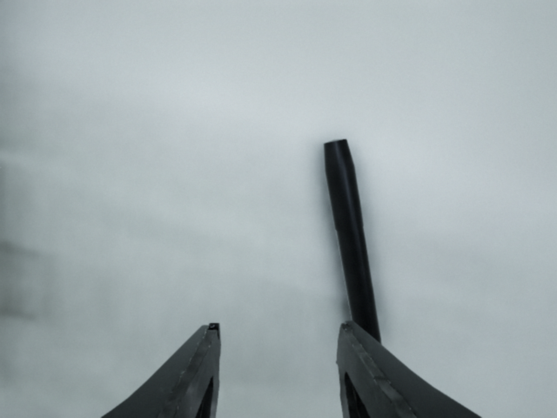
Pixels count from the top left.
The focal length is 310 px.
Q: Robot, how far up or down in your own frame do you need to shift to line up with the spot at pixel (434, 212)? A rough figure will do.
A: up 0.01m
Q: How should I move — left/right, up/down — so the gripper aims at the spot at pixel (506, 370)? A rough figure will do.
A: right 0.13m, down 0.08m
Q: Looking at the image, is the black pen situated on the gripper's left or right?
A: right
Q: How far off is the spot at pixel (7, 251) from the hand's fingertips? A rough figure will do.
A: 0.15m
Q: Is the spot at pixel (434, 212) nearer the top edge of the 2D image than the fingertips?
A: yes
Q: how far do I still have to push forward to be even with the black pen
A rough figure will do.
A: 0.05m
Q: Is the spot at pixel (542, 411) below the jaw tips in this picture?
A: yes
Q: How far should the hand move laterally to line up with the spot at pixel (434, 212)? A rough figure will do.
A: right 0.08m
